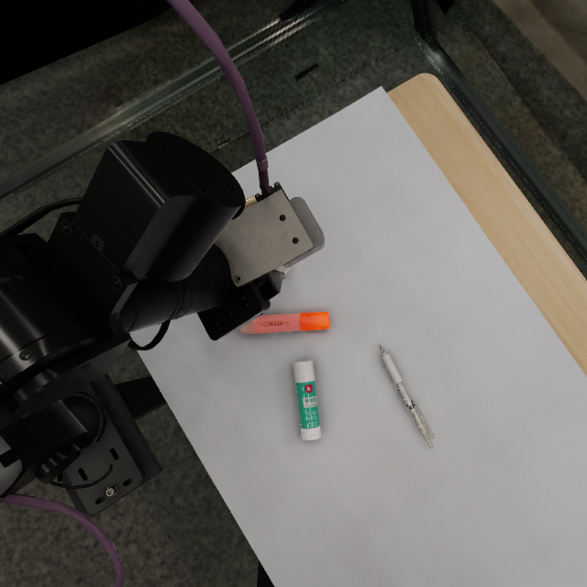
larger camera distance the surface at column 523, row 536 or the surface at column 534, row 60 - The surface at column 534, row 60.
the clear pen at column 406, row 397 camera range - 481 mm.
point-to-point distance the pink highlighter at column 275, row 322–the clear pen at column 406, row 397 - 197 mm.
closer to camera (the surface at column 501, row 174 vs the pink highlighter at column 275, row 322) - The pink highlighter at column 275, row 322.
